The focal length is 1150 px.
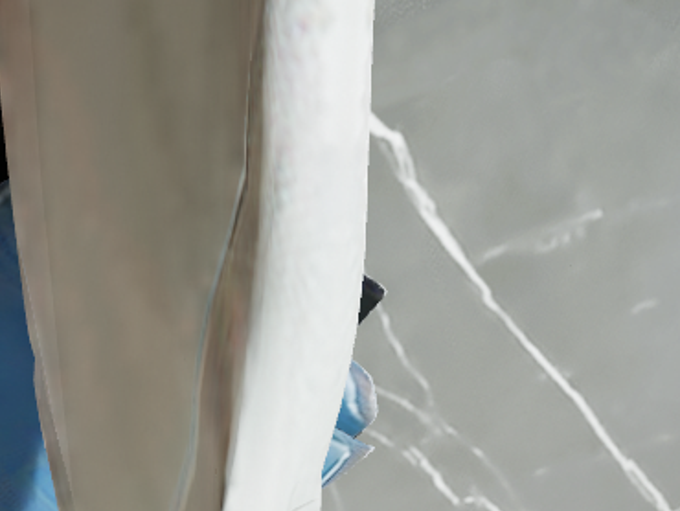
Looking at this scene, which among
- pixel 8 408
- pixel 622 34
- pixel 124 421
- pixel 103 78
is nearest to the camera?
pixel 103 78

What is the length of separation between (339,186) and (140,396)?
92 millimetres

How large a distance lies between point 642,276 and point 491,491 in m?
0.149

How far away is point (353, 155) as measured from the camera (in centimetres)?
13.9

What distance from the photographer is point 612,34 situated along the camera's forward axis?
1.892 feet

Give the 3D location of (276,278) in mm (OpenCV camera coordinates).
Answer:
(-8, 3, 143)

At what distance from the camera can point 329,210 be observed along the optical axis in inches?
5.51

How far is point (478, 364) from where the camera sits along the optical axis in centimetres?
62.4

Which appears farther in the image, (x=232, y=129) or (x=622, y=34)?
(x=622, y=34)

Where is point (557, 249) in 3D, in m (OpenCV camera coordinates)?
(0.115, -0.003, 0.614)

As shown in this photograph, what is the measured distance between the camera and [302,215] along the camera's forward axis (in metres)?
0.140

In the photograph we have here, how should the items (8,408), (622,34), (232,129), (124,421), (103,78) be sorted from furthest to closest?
(622,34) > (8,408) > (124,421) > (103,78) > (232,129)

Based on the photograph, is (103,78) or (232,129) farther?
(103,78)

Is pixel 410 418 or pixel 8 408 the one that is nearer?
pixel 8 408

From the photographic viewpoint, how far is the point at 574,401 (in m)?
0.660

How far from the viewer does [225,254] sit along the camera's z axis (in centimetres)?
16.0

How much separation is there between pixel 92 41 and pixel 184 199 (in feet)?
0.141

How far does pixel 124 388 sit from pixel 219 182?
0.248 ft

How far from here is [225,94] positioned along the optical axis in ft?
0.519

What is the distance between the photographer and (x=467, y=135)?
0.568m

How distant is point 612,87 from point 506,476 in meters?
0.228

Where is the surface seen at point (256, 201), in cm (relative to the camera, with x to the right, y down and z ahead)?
(-1.1, -0.7, 14.5)
